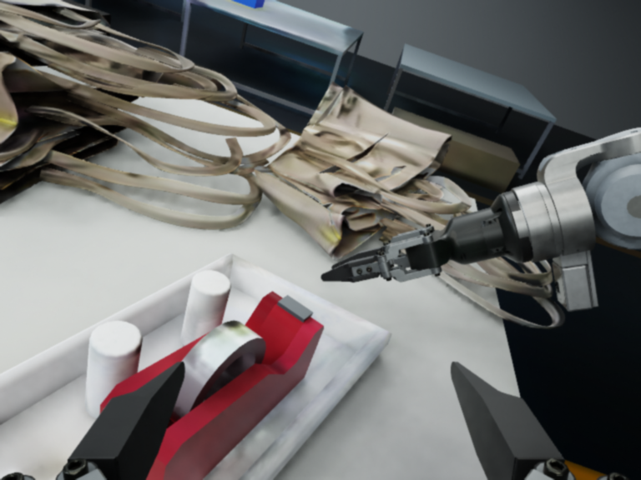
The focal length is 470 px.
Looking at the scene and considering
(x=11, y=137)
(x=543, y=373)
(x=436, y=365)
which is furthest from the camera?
(x=543, y=373)

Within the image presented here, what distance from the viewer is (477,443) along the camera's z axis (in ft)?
0.483

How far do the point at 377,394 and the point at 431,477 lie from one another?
0.092 meters

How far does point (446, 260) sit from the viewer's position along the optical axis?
0.437 meters

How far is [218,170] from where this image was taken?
67.7cm

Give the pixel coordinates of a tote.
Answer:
(15, 160)

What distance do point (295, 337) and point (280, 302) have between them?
1.41 inches

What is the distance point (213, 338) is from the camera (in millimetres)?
330

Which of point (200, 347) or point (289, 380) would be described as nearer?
point (200, 347)

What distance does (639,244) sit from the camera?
1.326ft

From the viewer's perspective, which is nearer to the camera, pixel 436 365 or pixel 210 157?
pixel 436 365

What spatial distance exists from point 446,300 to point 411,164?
0.289 m

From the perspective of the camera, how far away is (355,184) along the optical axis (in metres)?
0.732

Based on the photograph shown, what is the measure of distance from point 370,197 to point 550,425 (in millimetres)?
1328

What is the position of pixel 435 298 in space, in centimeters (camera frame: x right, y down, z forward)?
(16.1, 8.3, 65.6)

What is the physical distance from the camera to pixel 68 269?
0.496 m

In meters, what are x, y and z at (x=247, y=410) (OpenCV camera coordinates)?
(-0.056, 0.131, 0.359)

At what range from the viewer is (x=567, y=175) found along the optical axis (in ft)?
1.365
